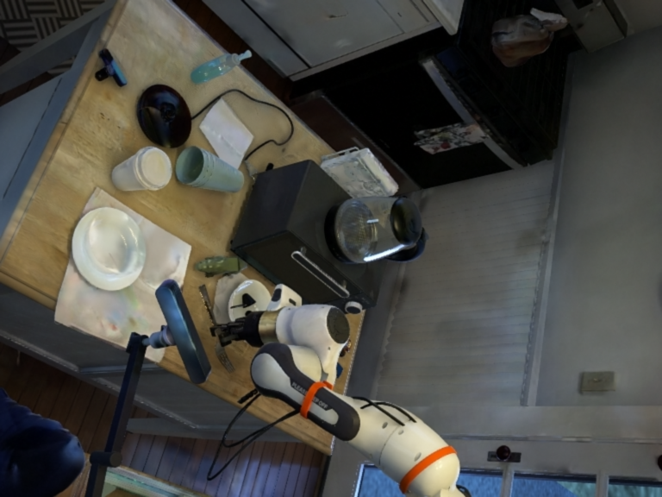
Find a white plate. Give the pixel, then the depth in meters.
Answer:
[106,239], 1.658 meters

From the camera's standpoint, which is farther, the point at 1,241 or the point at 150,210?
the point at 150,210

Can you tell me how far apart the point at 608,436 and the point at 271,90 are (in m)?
1.951

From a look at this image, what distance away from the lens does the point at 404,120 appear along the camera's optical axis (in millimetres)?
3353

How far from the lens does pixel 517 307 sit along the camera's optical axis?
3186 millimetres

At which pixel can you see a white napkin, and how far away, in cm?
(219, 128), 194.1 cm

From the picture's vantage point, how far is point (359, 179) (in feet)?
7.105

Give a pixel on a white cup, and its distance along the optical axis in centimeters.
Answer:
[128, 182], 165.7 centimeters

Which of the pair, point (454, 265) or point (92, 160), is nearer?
point (92, 160)

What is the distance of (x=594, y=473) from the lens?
2655 mm

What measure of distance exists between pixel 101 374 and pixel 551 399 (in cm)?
165.0

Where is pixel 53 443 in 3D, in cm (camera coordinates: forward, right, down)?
(132.4, -46.2, 32.4)

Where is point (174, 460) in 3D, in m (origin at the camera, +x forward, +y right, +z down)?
(2.818, -0.555, 0.751)

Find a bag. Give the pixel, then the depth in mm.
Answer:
(515, 30), 2936 mm

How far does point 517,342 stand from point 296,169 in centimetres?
155.8

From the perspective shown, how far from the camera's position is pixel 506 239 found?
11.168 feet

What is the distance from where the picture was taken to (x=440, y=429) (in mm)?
3105

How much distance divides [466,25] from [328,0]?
1.716ft

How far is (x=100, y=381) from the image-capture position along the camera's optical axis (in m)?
2.120

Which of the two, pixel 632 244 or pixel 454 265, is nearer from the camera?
pixel 632 244

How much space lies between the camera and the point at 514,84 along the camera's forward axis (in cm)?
319.5
